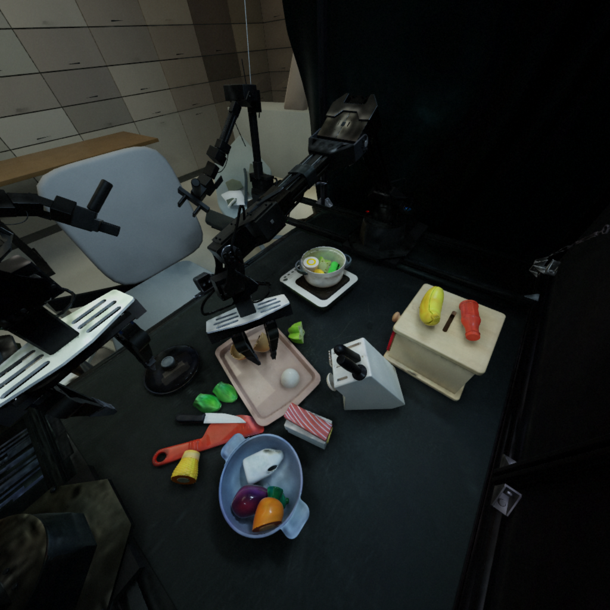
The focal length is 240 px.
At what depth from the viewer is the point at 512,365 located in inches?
19.13

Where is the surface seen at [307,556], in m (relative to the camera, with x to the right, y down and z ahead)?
(0.004, 0.342, 0.324)

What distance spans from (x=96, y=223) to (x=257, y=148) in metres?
0.578

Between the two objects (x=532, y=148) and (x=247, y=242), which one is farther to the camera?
(x=532, y=148)

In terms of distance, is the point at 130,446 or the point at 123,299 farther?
the point at 130,446

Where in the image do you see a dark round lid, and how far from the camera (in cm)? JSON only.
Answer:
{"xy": [176, 364], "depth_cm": 51.7}

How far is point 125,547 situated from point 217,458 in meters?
0.141

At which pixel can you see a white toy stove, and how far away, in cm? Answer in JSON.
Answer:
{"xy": [317, 295], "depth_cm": 60.9}

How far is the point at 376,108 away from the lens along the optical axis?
0.388 metres

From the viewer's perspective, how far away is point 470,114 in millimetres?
619

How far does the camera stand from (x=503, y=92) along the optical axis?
0.534 metres

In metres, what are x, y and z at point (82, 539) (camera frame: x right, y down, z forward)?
(-0.289, 0.305, 0.309)

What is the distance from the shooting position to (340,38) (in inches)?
24.79

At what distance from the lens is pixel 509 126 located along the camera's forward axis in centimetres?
54.5

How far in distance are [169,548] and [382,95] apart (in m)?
1.077

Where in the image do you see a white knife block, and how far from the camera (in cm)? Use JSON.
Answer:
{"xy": [364, 392], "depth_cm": 38.8}

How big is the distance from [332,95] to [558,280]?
0.802m

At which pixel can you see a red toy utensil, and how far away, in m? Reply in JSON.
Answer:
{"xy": [173, 452], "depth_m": 0.414}

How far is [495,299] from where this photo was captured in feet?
1.995

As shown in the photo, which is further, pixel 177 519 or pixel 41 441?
pixel 41 441

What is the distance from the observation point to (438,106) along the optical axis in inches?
26.64
